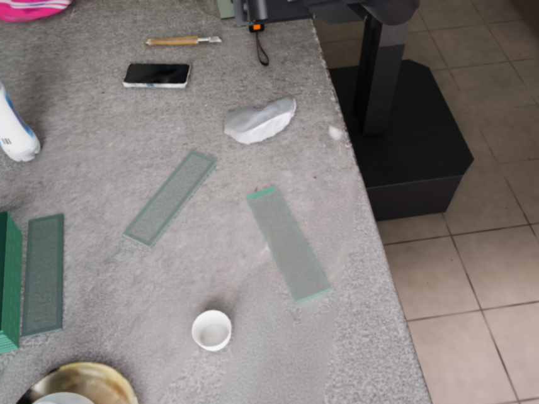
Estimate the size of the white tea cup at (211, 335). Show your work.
Real size ≈ 6.0 cm
Endpoints: (211, 310), (211, 350)
Size in pixels = 350 − 310 = 40 px
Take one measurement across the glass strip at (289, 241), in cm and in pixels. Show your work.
Real size ≈ 6.2 cm
Endpoints: (271, 251), (302, 235)
Size in pixels = √((302 − 271)² + (251 − 235)²) = 35 px
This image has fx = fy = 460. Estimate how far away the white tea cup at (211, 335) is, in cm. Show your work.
Depth = focal length × real size ÷ size in pixels = 460 × 6.0 ÷ 40 = 69.0 cm
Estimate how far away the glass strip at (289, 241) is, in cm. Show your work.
Depth = focal length × real size ÷ size in pixels = 460 × 6.2 ÷ 35 = 81.5 cm
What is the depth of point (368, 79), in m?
1.468
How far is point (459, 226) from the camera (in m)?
1.724
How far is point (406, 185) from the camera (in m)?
1.531
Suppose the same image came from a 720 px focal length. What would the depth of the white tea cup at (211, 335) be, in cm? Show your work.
Depth = focal length × real size ÷ size in pixels = 720 × 6.0 ÷ 40 = 108.0 cm
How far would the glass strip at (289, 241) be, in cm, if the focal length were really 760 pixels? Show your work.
Depth = focal length × real size ÷ size in pixels = 760 × 6.2 ÷ 35 = 134.6 cm
